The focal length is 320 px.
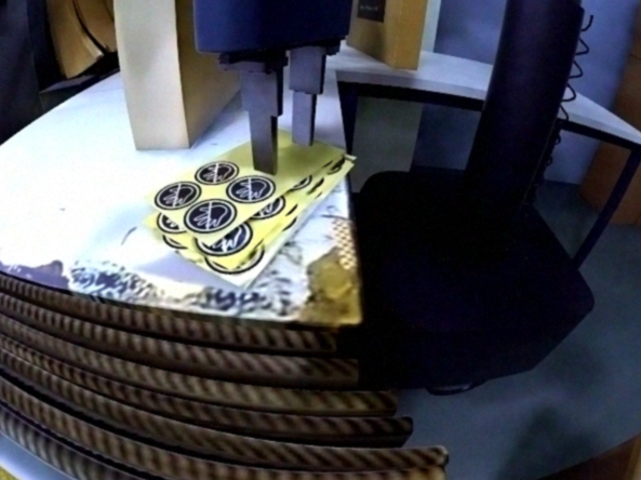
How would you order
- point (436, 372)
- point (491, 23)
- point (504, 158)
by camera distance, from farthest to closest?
1. point (491, 23)
2. point (436, 372)
3. point (504, 158)

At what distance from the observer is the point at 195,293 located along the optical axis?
0.573ft

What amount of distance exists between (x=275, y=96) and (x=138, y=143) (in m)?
0.20

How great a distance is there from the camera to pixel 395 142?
54.29 inches

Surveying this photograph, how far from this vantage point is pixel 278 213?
0.23 m

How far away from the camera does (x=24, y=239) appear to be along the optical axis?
191 mm

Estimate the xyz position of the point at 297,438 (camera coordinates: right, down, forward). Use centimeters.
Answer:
(-1.1, 8.7, 12.0)

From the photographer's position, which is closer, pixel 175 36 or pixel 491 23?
pixel 175 36

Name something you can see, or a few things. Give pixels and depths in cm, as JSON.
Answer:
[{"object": "sticker sheet", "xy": [249, 230], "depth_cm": 21.0}, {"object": "flat carton", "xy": [89, 470], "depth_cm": 8.5}]

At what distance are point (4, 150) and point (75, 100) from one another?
0.23m

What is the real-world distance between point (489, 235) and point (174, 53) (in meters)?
0.68

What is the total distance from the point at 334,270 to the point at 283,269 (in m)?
0.03

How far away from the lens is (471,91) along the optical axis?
631mm

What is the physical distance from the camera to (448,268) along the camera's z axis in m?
0.65

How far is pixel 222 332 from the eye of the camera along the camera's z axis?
0.481ft

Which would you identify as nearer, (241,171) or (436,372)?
(241,171)

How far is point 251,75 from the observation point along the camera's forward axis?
18.2 cm

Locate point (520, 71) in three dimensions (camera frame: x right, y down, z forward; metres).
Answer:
(0.353, -0.291, 0.424)
